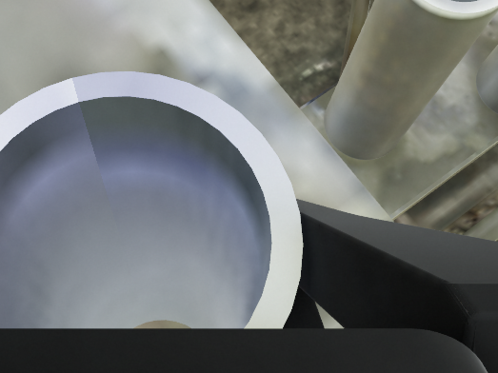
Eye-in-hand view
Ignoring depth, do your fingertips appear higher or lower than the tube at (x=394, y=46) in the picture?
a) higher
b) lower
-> b) lower
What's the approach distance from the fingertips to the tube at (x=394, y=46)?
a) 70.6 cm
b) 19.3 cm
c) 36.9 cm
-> b) 19.3 cm
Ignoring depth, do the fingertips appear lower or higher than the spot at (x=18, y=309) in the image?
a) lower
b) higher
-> b) higher
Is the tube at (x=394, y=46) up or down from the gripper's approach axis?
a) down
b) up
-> a) down
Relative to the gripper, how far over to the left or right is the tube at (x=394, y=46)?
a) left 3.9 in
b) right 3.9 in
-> b) right 3.9 in
